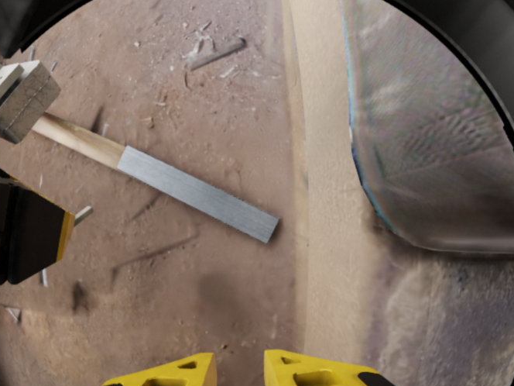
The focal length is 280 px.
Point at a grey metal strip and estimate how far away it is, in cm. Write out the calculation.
Pixel: (190, 195)
Opposite edges: (121, 155), (273, 231)
Size in the image = √((273 - 121)² + (231 - 155)²) = 170 px
True size ≈ 15.2 cm
Distance from the camera = focal length · true size / size in the image = 280 · 15.2 / 170 = 25.0 cm
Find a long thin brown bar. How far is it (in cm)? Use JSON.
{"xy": [112, 151], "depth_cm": 24.6}
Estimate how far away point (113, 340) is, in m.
0.251
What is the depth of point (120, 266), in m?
0.250
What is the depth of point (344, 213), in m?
0.158
